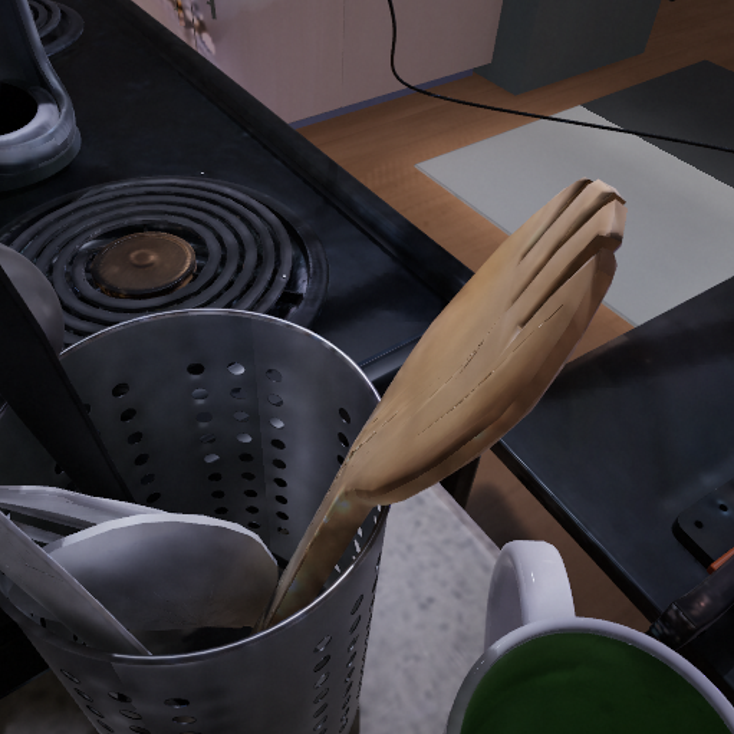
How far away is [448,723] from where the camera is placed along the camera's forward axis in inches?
7.24

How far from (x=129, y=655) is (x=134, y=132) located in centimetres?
51.1

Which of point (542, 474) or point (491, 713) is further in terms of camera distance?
point (542, 474)

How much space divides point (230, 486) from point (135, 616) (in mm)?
96

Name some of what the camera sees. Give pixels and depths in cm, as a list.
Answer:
- black handled utensil (56, 423): 20.0 cm
- small white utensil (52, 494): 17.2 cm
- wooden spatula (479, 358): 15.1 cm
- white spatula (107, 634): 16.5 cm

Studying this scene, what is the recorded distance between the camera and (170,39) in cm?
67.3

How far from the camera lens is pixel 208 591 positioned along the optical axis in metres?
0.226

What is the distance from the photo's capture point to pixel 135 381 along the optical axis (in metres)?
0.251

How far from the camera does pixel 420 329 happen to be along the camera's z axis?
43.1 centimetres

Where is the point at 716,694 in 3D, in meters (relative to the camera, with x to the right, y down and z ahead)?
(0.096, 0.090, 0.193)

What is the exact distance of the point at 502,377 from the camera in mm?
133

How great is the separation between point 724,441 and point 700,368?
3.00 inches

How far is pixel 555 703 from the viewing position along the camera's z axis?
0.801ft

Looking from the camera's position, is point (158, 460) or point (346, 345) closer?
point (158, 460)

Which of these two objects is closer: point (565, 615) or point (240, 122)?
point (565, 615)

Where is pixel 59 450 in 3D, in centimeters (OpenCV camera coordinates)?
(-9.4, 2.6, 21.2)

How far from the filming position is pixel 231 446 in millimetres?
296

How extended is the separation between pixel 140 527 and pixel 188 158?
1.416 feet
